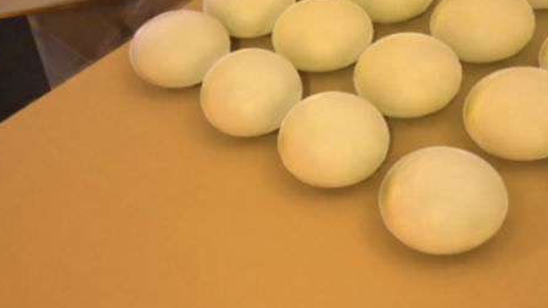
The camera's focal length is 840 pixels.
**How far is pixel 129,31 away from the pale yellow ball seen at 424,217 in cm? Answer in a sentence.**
The segment joining pixel 129,31 and the pale yellow ball seen at 424,217 has a length of 34.6 centimetres.

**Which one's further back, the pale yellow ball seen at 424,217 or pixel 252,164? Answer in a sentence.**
Of the pale yellow ball seen at 424,217 and pixel 252,164, the one with the larger depth is pixel 252,164.

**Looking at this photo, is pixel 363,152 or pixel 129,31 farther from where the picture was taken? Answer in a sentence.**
Comparing how far pixel 363,152 and pixel 129,31 are from the camera, the farther is pixel 129,31.

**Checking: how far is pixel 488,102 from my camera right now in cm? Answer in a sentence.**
The image puts pixel 488,102 at a depth of 35.6 centimetres.

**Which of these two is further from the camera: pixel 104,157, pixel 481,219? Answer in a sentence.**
Given pixel 104,157 and pixel 481,219, the farther one from the lens is pixel 104,157.

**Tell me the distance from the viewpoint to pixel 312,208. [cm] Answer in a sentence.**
Measured from the camera, pixel 312,208 is 35.4 centimetres away.

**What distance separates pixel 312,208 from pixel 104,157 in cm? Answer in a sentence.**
The distance from pixel 312,208 to pixel 104,157 is 10.6 centimetres.

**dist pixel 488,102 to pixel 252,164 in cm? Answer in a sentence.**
Pixel 488,102 and pixel 252,164 sit about 10.8 centimetres from each other.

